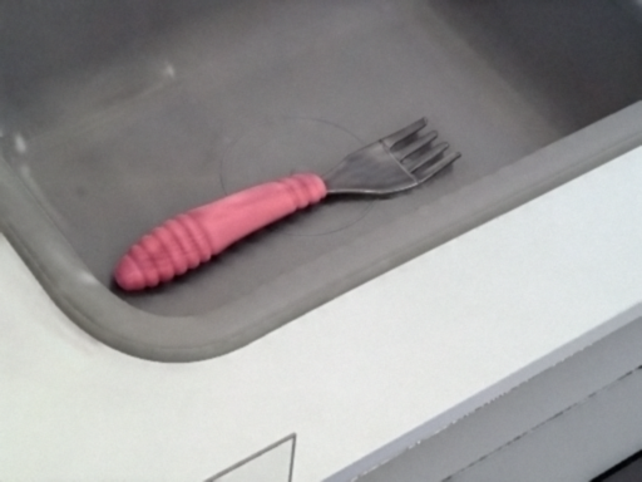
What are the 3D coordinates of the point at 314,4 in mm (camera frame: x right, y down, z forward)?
(-3, -93, 651)

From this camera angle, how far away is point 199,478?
44.3cm

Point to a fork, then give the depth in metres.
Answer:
(218, 216), 0.565 metres

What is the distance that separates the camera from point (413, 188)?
603mm

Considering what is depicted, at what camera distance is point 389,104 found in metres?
0.629

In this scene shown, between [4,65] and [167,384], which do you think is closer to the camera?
[167,384]

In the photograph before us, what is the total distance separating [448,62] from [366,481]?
0.705 ft

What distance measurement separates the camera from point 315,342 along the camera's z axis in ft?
1.557

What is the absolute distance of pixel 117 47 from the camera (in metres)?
0.611

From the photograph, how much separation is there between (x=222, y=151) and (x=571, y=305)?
0.555ft

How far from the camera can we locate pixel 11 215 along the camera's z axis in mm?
489

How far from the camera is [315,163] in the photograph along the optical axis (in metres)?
0.607

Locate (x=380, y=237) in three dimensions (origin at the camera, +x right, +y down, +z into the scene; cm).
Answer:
(1.8, -0.1, 49.4)

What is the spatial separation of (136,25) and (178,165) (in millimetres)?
55

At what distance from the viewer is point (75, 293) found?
0.472 metres

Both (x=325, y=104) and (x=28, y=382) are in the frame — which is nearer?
(x=28, y=382)
